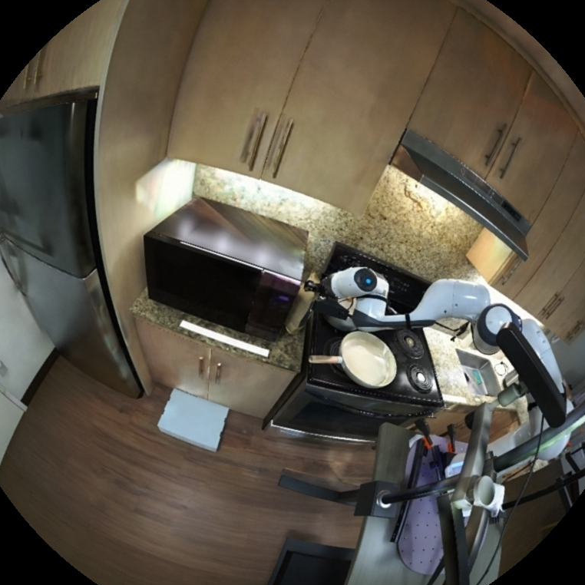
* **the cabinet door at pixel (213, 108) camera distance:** 643 mm
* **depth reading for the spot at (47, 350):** 1074 mm
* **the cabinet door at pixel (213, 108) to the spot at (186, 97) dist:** 123 mm
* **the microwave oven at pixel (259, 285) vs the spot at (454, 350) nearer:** The microwave oven at pixel (259, 285)
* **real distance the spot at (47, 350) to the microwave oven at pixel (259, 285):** 1747 mm
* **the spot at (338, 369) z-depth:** 999 mm
